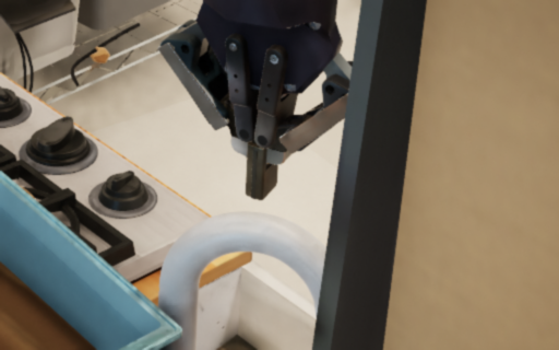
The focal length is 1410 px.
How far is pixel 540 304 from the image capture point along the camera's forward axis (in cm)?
46.6

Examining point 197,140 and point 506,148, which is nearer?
point 506,148

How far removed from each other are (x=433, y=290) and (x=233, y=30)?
0.310 metres

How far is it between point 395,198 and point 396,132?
29 millimetres

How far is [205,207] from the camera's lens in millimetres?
2078

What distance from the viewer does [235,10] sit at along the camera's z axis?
29.02 inches

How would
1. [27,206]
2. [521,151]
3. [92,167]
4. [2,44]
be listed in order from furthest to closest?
1. [2,44]
2. [92,167]
3. [27,206]
4. [521,151]

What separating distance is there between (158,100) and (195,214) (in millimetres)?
1298

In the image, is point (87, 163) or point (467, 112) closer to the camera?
point (467, 112)

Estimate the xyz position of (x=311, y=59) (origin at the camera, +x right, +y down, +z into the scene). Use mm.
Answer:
(17, -62, 764)

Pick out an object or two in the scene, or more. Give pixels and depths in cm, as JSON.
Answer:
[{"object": "stove knob", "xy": [44, 146], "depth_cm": 107.6}, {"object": "blue planter box", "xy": [57, 253], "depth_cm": 75.3}]

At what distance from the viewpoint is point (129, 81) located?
2.369m

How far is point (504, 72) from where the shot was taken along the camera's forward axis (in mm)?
440

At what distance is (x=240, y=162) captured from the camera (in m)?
2.181

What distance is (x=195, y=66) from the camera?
0.806m

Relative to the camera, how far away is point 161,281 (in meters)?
0.718

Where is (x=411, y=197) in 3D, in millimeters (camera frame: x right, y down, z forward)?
(46, 8, 495)

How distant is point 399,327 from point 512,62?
132mm
